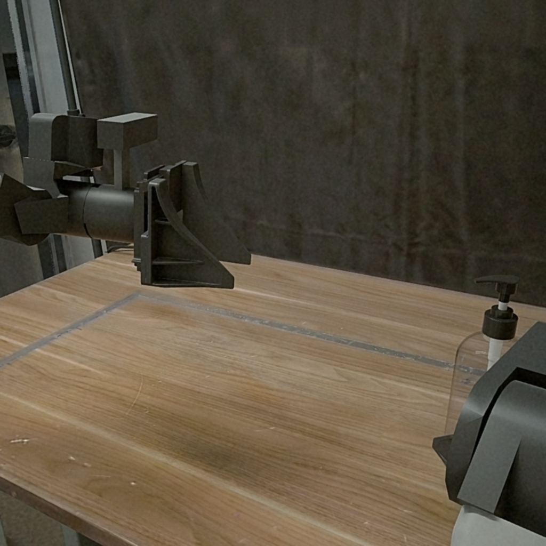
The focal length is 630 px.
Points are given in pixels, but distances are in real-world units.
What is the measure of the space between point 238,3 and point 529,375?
1048 mm

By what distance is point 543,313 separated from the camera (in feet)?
3.420

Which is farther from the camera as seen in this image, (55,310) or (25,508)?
(25,508)

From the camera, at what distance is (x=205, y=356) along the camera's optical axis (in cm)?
94.6

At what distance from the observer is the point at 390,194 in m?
1.140

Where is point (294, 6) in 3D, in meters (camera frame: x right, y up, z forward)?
(0.038, 0.481, 1.143)

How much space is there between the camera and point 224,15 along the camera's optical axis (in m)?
1.189

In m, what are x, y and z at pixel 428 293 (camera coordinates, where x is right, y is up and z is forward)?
(0.279, -0.037, 1.132)

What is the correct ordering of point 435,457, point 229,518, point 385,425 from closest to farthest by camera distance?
point 229,518 < point 435,457 < point 385,425

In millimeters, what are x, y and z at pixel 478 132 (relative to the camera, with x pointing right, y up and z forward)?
(335, 229, 1034)

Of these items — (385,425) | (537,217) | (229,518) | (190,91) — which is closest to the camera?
(229,518)

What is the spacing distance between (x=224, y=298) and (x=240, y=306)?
0.048 m

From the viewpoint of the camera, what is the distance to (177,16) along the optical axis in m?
1.239

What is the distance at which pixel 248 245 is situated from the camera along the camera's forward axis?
1355 millimetres

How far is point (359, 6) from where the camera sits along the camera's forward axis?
1076 mm

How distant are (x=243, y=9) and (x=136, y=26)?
25.6 centimetres

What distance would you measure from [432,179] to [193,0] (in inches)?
22.47

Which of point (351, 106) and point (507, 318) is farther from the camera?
point (351, 106)

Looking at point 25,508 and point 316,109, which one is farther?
point 25,508

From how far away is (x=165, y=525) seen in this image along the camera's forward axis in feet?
2.067

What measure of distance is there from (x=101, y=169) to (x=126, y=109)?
163 mm

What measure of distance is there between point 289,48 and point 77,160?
2.169 feet

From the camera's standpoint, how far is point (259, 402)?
827mm
